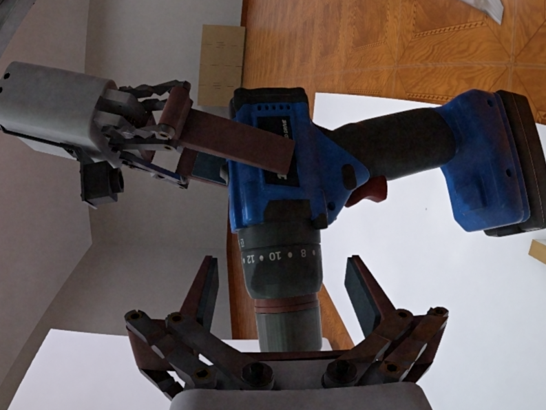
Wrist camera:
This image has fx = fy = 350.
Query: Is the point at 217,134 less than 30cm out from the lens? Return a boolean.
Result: true
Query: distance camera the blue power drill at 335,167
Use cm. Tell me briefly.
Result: Somewhere near 21.9cm.
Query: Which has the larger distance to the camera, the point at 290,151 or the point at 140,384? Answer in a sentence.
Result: The point at 140,384 is more distant.
